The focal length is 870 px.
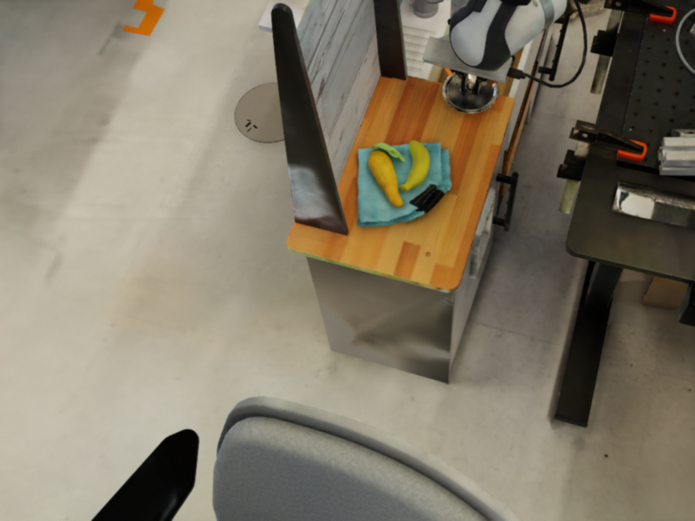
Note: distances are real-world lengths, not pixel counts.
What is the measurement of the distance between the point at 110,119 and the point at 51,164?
7.66 inches

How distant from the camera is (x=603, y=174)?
1256 mm

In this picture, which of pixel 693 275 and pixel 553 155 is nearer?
pixel 693 275

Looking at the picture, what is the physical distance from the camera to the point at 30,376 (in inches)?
78.69

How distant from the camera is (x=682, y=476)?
1.77m

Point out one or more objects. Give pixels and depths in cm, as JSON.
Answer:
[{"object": "angle bar", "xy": [632, 194], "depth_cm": 121.3}, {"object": "yellow banana", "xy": [412, 179], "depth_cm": 144.2}, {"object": "black bar handle", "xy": [567, 16], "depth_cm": 213.3}, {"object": "yellow squash", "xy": [385, 182], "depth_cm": 143.3}]

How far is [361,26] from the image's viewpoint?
1.40 metres

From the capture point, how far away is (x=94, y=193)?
87.26 inches

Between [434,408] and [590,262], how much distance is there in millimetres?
484

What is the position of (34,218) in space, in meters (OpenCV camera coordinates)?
(-0.788, -0.107, 2.198)

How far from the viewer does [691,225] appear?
120.0cm

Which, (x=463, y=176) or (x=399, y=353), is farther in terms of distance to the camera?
(x=399, y=353)

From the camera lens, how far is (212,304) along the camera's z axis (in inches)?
80.45

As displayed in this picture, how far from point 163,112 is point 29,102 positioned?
383mm

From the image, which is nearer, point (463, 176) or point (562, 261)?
point (463, 176)

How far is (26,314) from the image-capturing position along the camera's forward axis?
2073mm

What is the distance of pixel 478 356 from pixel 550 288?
0.23 metres

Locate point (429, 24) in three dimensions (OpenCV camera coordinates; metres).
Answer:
(0.154, -0.444, 1.636)
